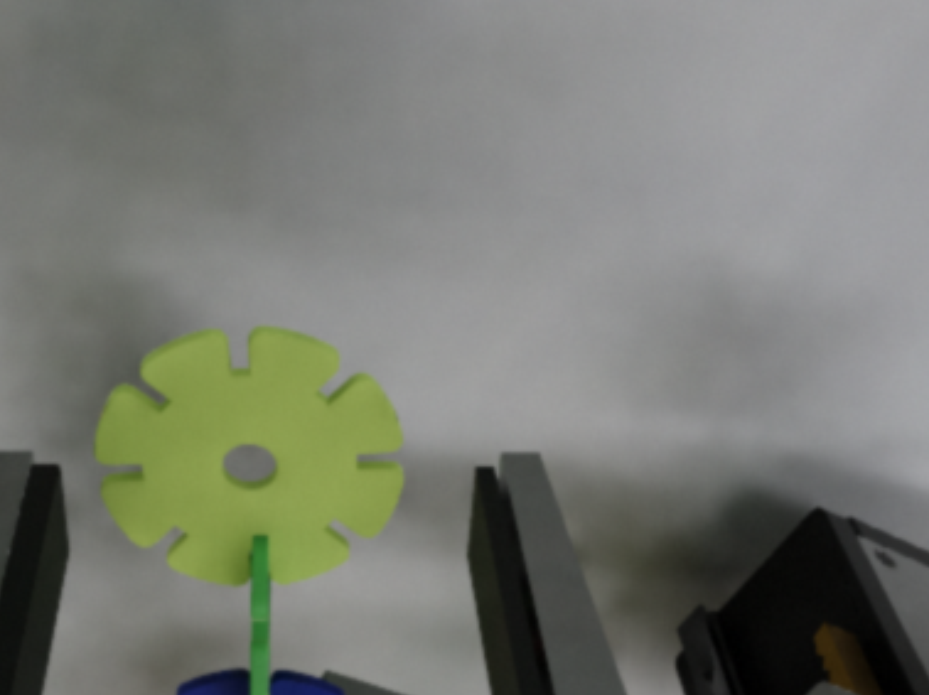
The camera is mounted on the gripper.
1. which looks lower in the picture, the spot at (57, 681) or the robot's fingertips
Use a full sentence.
The spot at (57, 681) is lower in the picture.
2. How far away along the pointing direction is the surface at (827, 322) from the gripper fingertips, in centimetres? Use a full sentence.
The axial distance from the jaws to the surface at (827, 322) is 9.4 cm.
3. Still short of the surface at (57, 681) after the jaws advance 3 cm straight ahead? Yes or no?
Yes.
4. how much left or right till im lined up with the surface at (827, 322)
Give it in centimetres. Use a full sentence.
For the fingers to line up with the surface at (827, 322), the hand should shift 9.8 cm right.
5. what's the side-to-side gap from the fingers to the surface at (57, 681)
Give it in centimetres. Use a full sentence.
Measured sideways from the fingers, the position of the surface at (57, 681) is 3.6 cm left.
